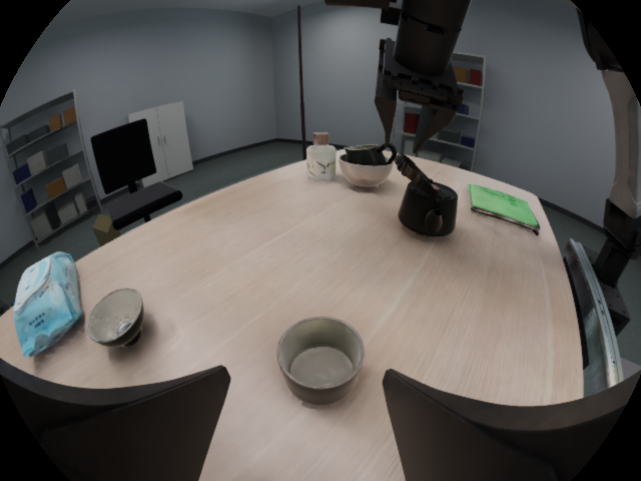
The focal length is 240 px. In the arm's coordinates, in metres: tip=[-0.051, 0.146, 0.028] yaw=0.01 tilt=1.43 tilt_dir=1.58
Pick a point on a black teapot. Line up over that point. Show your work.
Black teapot: at (417, 214)
Spot straight below the gripper: (311, 416)
Gap right in the picture ≈ 0.141 m
Gap up in the picture ≈ 0.235 m
Picture right, in the arm's axes = (cos(yaw), sin(yaw)) = (cos(0.01), sin(0.01)) = (1.000, 0.010)
Picture up, in the arm's axes = (-sin(yaw), cos(yaw)) = (-0.010, 1.000)
Move = gap right × picture right + gap up × picture up = 0.141 × (1.000, 0.010) + 0.235 × (-0.010, 1.000) = (0.139, 0.236) m
Goal = tip + move = (-0.051, 0.146) + (0.139, 0.236) = (0.088, 0.382) m
Length of the move = √(0.139² + 0.236²) = 0.274 m
Lined up to begin with (within 0.02 m)? 0.274 ≥ 0.02, so no
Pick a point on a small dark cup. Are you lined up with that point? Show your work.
Small dark cup: at (322, 351)
Spot straight below the gripper: (311, 416)
Gap right in the picture ≈ 0.008 m
Gap up in the picture ≈ 0.053 m
Picture right, in the arm's axes = (cos(yaw), sin(yaw)) = (cos(0.01), sin(0.01)) = (1.000, 0.010)
Picture up, in the arm's axes = (-sin(yaw), cos(yaw)) = (-0.010, 1.000)
Move = gap right × picture right + gap up × picture up = 0.008 × (1.000, 0.010) + 0.053 × (-0.010, 1.000) = (0.007, 0.053) m
Goal = tip + move = (-0.051, 0.146) + (0.007, 0.053) = (-0.044, 0.199) m
Length of the move = √(0.007² + 0.053²) = 0.053 m
Lined up (within 0.02 m)? 0.053 ≥ 0.02, so no
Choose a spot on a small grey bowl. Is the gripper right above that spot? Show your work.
Small grey bowl: at (123, 315)
Spot straight below the gripper: (311, 416)
Gap right in the picture ≈ -0.205 m
Gap up in the picture ≈ 0.066 m
Picture right, in the arm's axes = (cos(yaw), sin(yaw)) = (cos(0.01), sin(0.01)) = (1.000, 0.010)
Picture up, in the arm's axes = (-sin(yaw), cos(yaw)) = (-0.010, 1.000)
Move = gap right × picture right + gap up × picture up = -0.205 × (1.000, 0.010) + 0.066 × (-0.010, 1.000) = (-0.206, 0.064) m
Goal = tip + move = (-0.051, 0.146) + (-0.206, 0.064) = (-0.257, 0.210) m
Length of the move = √((-0.206)² + 0.064²) = 0.216 m
Lined up (within 0.02 m)? 0.216 ≥ 0.02, so no
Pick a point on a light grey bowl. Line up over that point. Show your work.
Light grey bowl: at (379, 174)
Spot straight below the gripper: (311, 416)
Gap right in the picture ≈ 0.121 m
Gap up in the picture ≈ 0.393 m
Picture right, in the arm's axes = (cos(yaw), sin(yaw)) = (cos(0.01), sin(0.01)) = (1.000, 0.010)
Picture up, in the arm's axes = (-sin(yaw), cos(yaw)) = (-0.010, 1.000)
Move = gap right × picture right + gap up × picture up = 0.121 × (1.000, 0.010) + 0.393 × (-0.010, 1.000) = (0.117, 0.394) m
Goal = tip + move = (-0.051, 0.146) + (0.117, 0.394) = (0.066, 0.540) m
Length of the move = √(0.117² + 0.394²) = 0.411 m
Lined up to begin with (within 0.02 m)? 0.411 ≥ 0.02, so no
